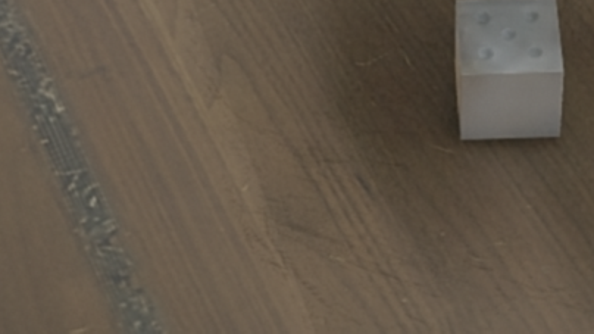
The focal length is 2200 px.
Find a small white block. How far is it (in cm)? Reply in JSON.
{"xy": [521, 64], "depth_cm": 113.3}
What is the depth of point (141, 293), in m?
1.101
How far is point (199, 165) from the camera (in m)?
1.159
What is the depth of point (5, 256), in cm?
111.8
